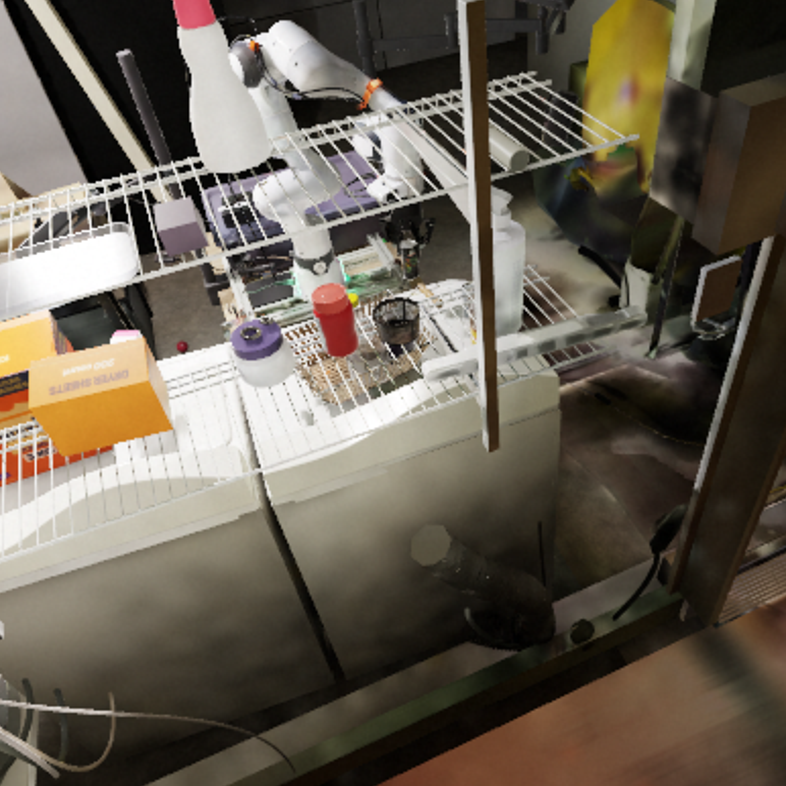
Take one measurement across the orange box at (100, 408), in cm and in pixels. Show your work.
Actual size ~ 16.0 cm
Opposite edges: (86, 350), (110, 445)
Size in the image = sqrt((110 - 86)**2 + (445 - 350)**2) = 98 px
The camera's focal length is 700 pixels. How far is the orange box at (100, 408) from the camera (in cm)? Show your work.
Depth = focal length * actual size / size in the image = 700 * 16.0 / 98 = 114.3 cm
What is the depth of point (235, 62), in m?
1.66
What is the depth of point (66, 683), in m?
1.68
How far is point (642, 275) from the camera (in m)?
3.01
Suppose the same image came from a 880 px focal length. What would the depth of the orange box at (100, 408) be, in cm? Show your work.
Depth = focal length * actual size / size in the image = 880 * 16.0 / 98 = 143.7 cm
